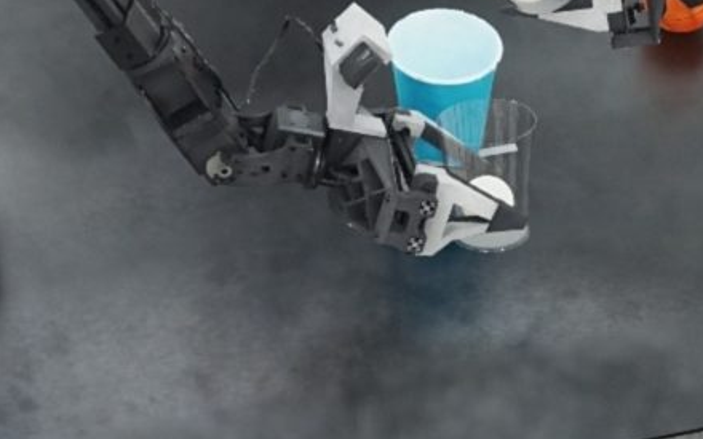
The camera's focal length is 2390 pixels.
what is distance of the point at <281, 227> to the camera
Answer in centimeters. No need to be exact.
189 centimetres

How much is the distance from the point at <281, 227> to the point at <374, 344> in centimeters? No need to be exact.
15 centimetres

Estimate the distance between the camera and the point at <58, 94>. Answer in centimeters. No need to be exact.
201 centimetres

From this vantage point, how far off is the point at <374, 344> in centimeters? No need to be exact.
180 centimetres

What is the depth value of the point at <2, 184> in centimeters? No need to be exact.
193 centimetres

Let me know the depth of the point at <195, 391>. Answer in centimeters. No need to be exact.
176 centimetres

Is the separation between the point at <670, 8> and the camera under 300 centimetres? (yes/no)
yes

